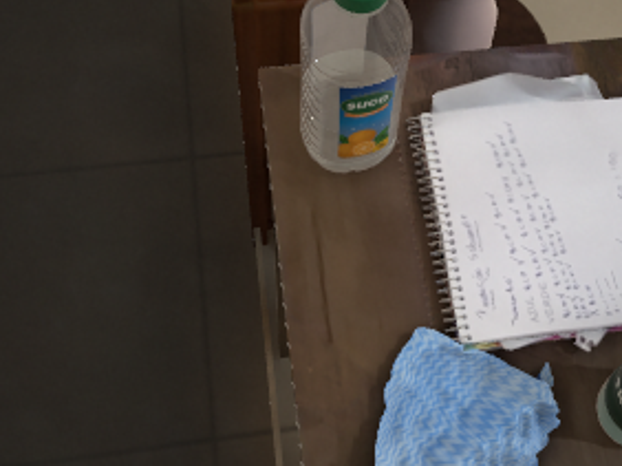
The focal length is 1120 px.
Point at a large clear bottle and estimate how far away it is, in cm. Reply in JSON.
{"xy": [360, 78], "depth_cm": 81.2}
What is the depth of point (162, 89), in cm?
183.4
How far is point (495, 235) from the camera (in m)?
0.918
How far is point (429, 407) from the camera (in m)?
0.864
